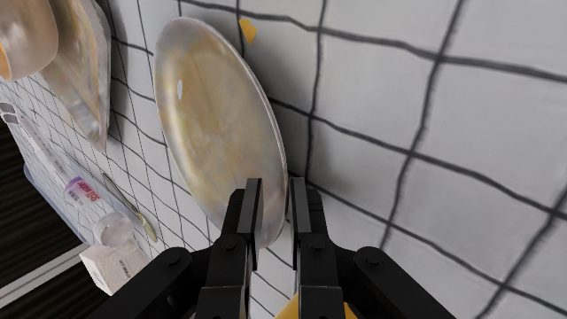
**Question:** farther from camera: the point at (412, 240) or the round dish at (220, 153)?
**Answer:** The round dish at (220, 153) is the more distant one.

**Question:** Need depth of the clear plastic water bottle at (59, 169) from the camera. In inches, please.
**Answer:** 18.0 inches from the camera.

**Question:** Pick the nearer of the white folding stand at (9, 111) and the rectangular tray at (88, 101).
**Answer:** The rectangular tray is closer to the camera.

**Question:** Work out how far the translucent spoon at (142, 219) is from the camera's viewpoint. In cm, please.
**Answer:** That's 39.1 centimetres.

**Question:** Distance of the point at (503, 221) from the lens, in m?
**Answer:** Roughly 0.114 metres.

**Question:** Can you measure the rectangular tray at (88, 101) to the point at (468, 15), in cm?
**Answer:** About 36.4 centimetres apart.

